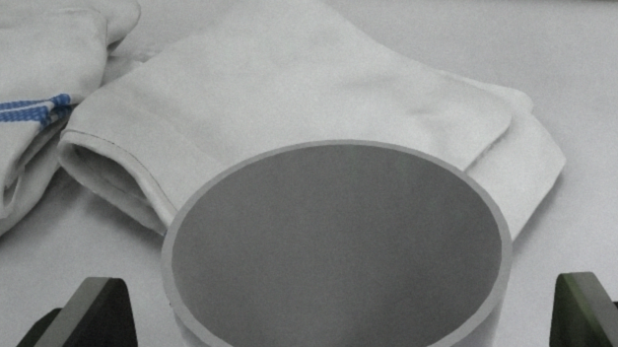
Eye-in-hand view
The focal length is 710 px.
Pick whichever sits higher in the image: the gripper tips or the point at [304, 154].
The point at [304, 154].
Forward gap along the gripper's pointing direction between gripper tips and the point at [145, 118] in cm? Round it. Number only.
13
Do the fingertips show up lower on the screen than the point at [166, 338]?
No.
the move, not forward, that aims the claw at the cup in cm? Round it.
right 1, down 2
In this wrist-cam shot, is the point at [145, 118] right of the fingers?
No.
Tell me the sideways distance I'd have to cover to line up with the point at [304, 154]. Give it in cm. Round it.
left 1
